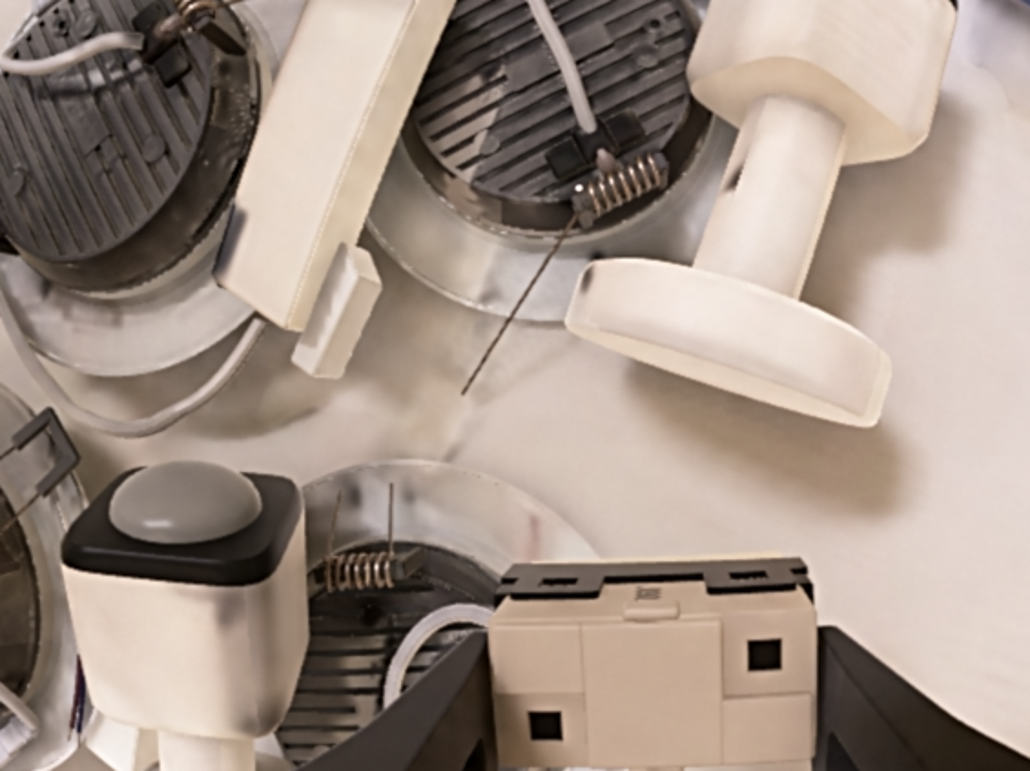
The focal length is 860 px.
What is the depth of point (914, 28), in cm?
16.1
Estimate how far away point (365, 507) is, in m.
0.210
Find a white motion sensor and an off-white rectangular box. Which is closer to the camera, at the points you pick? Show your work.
White motion sensor: pixel (870, 57), depth ≈ 15.6 cm
Off-white rectangular box: pixel (684, 649), depth ≈ 9.8 cm
Compare the depths: 9.8 < 15.6
Closer to the camera: off-white rectangular box
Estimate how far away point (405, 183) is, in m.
0.210
